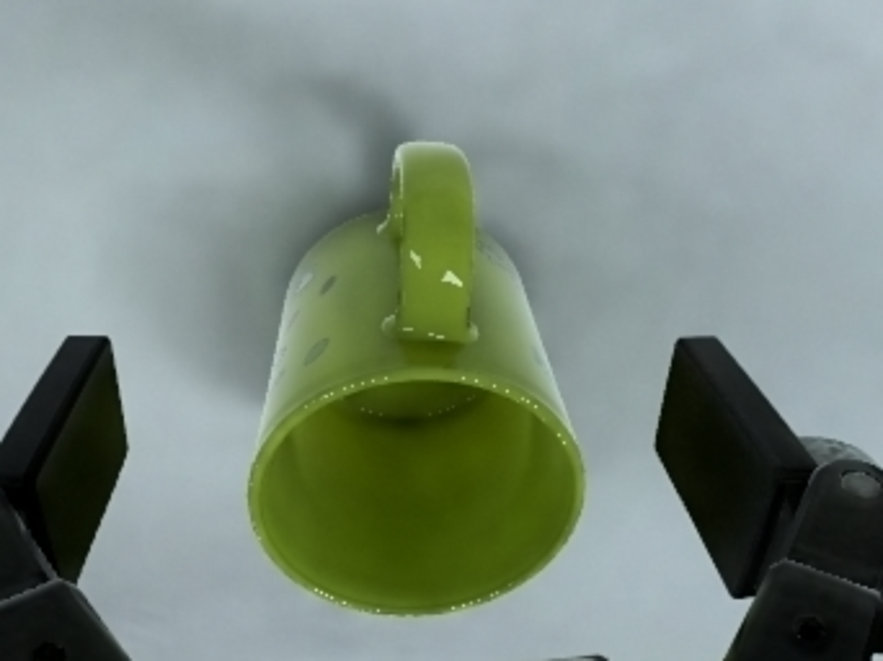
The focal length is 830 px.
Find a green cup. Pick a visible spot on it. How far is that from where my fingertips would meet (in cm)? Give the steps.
Where the fingertips would meet: at (395, 352), depth ≈ 13.6 cm
Green cup: at (478, 445), depth ≈ 26.5 cm
Ahead = object depth − fingertip depth = 26.5 − 13.6 = 12.9 cm
Right of the fingertips ≈ 3.4 cm
Down from the fingertips ≈ 4.7 cm
Distance = √(ahead² + right² + down²) = √(12.9² + 3.4² + 4.7²) = 14.1 cm
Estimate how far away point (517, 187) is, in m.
0.263
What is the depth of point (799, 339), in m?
0.287
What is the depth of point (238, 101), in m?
0.253
